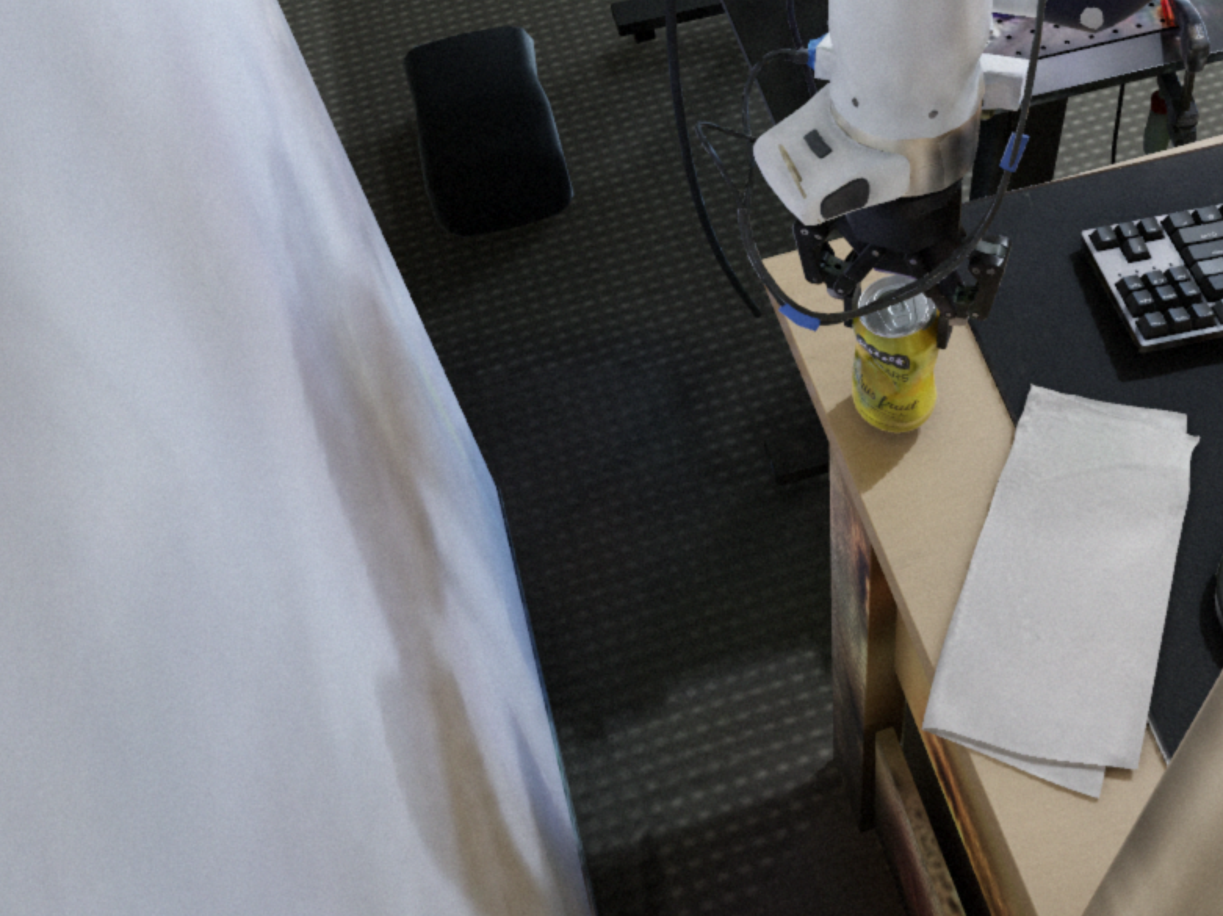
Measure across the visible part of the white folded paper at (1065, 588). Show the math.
Real size ≈ 13.5 cm
Edge pixels: (969, 567), (1166, 611)
Apparent size = √((1166 − 969)² + (611 − 567)²) = 202 px
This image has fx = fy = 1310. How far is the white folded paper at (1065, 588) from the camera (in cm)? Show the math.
Depth = focal length × real size / apparent size = 1310 × 13.5 / 202 = 87.5 cm
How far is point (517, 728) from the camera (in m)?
1.365
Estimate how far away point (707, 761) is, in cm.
165.0
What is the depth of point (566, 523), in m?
1.861
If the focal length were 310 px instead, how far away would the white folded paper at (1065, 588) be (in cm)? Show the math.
Depth = focal length × real size / apparent size = 310 × 13.5 / 202 = 20.7 cm
